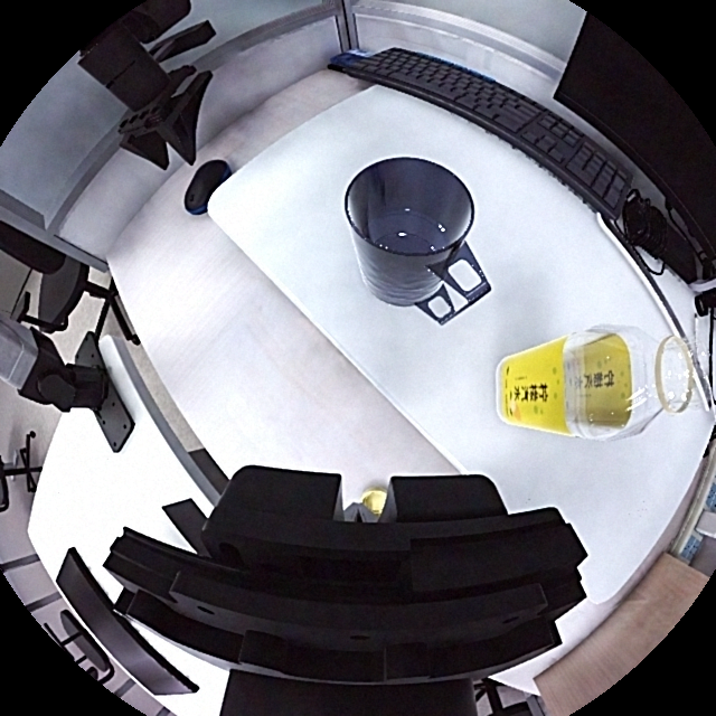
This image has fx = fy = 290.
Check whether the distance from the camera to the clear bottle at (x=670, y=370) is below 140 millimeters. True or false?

True.

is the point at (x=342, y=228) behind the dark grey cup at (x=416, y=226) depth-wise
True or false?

True.

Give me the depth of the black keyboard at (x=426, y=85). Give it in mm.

Approx. 248 millimeters.

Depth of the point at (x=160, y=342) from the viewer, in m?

Approx. 0.311 meters.

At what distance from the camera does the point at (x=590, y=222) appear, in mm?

Approx. 224 millimeters.

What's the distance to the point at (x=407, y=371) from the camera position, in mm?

Approx. 224 millimeters.

